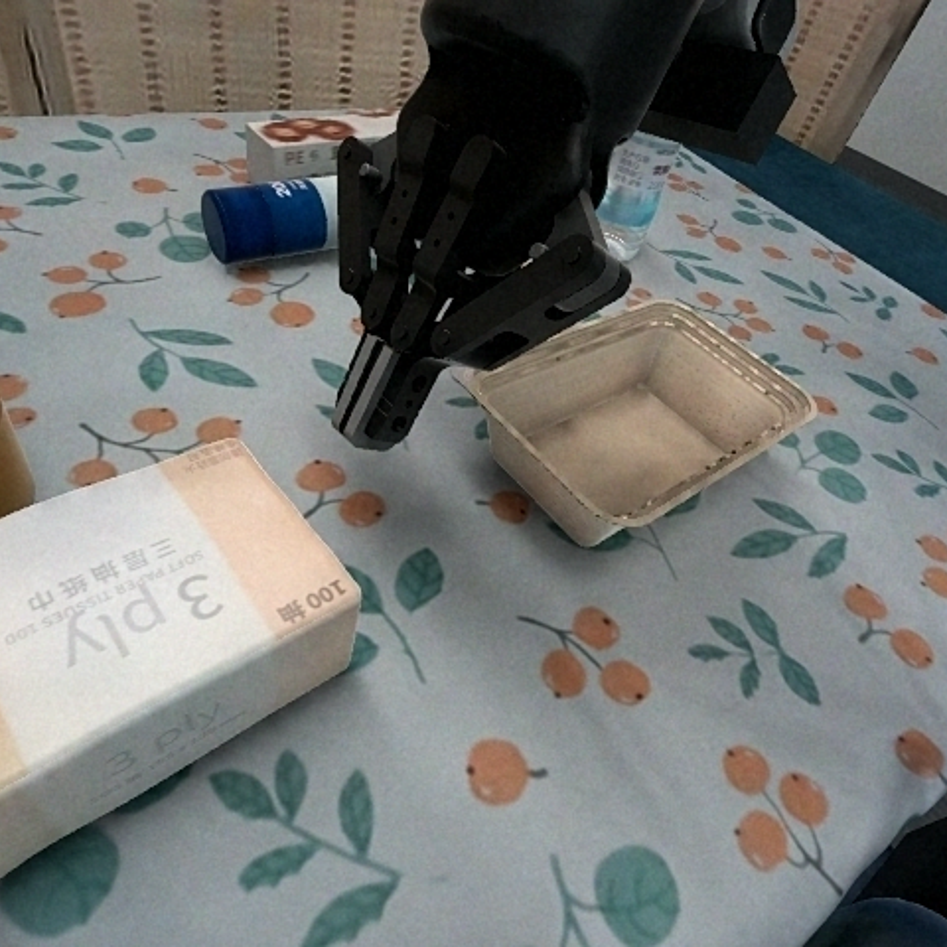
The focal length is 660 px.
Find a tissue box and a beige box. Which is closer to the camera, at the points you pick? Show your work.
Tissue box: pixel (125, 579), depth: about 21.3 cm
Beige box: pixel (602, 409), depth: about 41.4 cm
Compare the depths: 21.3 < 41.4
Closer to the camera: tissue box
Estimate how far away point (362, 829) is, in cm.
23.0
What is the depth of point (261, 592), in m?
0.220
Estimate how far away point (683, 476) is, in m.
0.386
